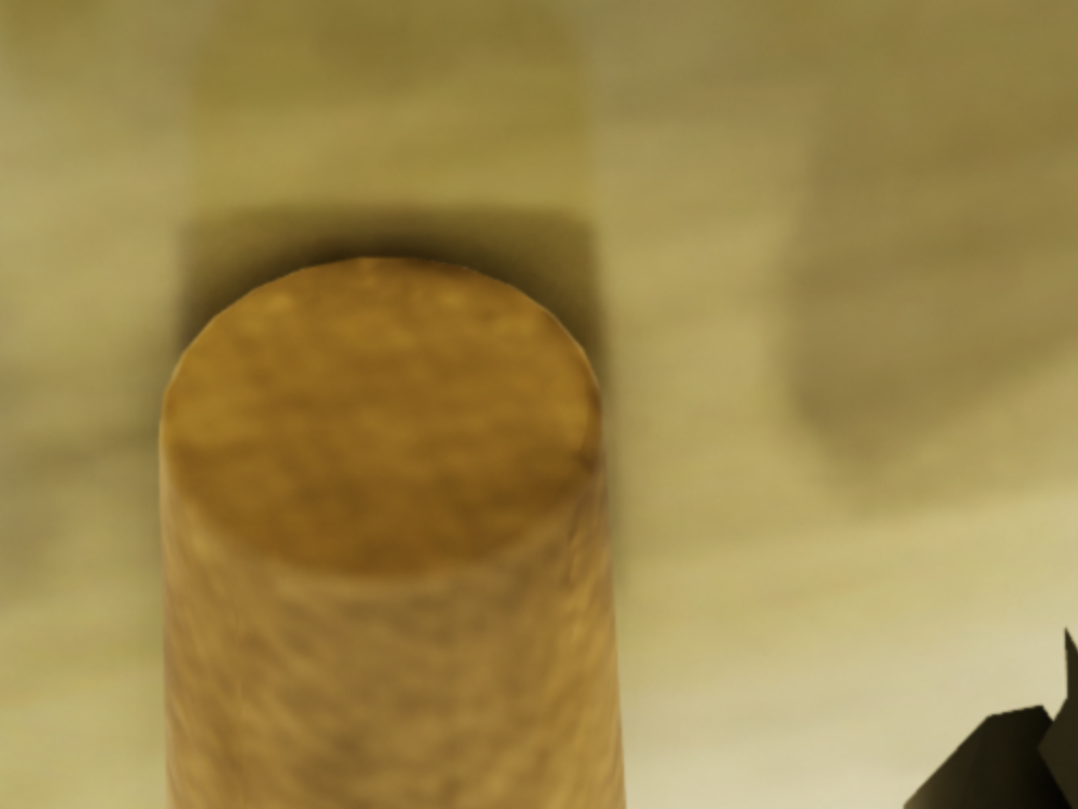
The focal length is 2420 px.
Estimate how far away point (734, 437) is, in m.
0.115
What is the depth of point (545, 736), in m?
0.102
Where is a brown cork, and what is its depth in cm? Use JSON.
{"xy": [343, 597], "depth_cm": 9.2}
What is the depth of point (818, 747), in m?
0.140
